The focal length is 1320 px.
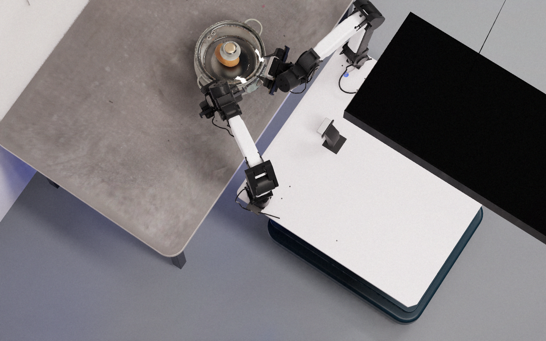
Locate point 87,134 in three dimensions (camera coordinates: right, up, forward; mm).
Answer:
(-637, 124, 4537)

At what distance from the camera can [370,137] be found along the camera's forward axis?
453.0 cm

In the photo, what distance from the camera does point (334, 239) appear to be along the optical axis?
4440 millimetres

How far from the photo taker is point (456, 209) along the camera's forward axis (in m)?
4.46

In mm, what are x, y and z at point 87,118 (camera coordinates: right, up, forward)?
(-638, 180, 4551)

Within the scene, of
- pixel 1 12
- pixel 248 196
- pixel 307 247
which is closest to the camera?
pixel 1 12

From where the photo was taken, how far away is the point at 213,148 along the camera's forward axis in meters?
4.53

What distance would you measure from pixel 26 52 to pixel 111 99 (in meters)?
0.35

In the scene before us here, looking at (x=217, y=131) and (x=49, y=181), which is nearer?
(x=217, y=131)

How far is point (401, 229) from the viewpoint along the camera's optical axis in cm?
444.2

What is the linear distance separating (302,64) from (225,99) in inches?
10.57

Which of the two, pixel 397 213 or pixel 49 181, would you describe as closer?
pixel 397 213

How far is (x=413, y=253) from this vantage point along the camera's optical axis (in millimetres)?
4420

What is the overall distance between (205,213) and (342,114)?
0.58 metres

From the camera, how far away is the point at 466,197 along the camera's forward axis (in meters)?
4.46

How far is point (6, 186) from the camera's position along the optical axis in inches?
198.02

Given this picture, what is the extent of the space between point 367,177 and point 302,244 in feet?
2.21
